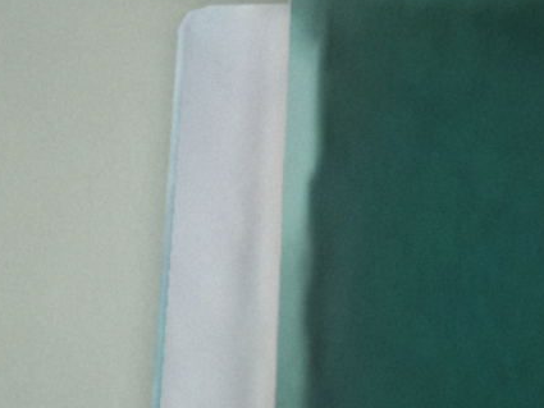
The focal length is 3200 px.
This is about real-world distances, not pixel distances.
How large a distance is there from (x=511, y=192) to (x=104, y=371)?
136 mm

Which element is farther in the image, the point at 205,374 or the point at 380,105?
the point at 380,105

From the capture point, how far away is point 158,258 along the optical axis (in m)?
1.004

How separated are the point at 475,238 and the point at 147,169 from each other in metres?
0.120

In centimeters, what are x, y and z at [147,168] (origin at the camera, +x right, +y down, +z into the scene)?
(-4.0, -1.2, 103.1)

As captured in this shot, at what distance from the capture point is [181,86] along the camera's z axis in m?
1.035

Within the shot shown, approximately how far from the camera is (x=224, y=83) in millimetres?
1034

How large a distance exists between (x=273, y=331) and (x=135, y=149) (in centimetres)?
10.5

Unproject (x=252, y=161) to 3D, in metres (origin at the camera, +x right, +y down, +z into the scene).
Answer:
(-0.006, -0.013, 1.009)

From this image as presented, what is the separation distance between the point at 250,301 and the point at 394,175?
63 millimetres

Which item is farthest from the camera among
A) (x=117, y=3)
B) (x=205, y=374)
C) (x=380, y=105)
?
(x=117, y=3)

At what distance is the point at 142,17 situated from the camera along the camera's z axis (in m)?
1.079

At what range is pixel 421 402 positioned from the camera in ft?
3.049

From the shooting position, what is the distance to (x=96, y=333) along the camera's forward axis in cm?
98.5

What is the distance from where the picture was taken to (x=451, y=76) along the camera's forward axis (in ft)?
3.346

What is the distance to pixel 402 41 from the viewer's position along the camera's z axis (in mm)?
1032

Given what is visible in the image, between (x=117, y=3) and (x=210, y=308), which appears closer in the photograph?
(x=210, y=308)

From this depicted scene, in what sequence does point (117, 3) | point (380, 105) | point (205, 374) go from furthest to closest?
1. point (117, 3)
2. point (380, 105)
3. point (205, 374)

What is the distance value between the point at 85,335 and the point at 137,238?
0.042 metres

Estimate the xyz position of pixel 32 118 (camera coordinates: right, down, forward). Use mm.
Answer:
(-79, -28, 1050)

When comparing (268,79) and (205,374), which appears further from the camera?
(268,79)

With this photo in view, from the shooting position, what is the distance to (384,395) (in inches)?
36.69

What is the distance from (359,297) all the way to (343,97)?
85 millimetres
